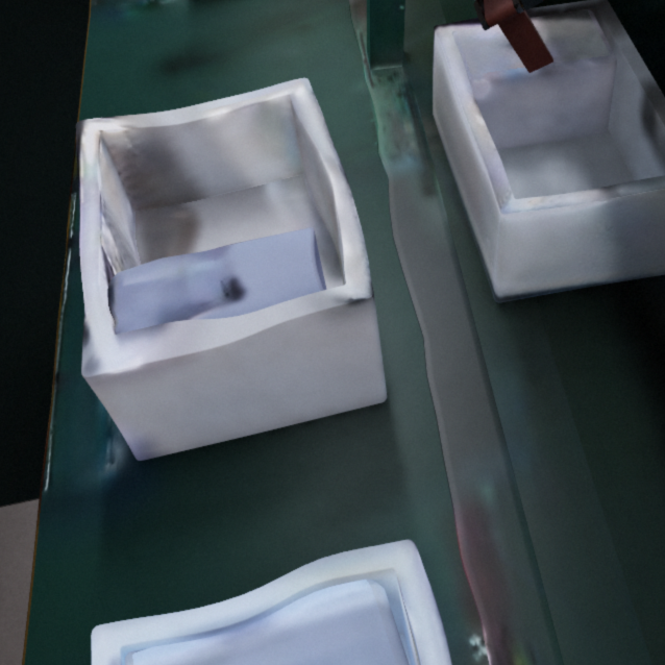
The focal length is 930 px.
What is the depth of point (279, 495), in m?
0.692
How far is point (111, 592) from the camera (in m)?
0.649
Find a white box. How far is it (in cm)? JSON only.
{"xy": [239, 166], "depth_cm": 84.8}
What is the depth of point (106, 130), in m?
0.785
